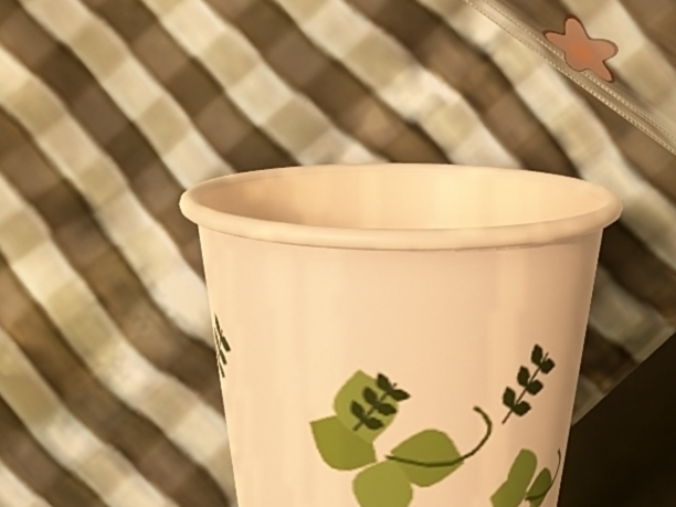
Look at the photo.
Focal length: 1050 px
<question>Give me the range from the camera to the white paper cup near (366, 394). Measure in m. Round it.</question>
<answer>0.15 m, roughly.</answer>
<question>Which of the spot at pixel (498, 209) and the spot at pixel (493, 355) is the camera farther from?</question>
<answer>The spot at pixel (498, 209) is the farther one.</answer>
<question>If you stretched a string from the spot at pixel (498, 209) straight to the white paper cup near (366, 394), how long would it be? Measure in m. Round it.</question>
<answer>Approximately 0.07 m.</answer>
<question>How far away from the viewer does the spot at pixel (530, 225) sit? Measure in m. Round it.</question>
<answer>0.15 m from the camera.</answer>
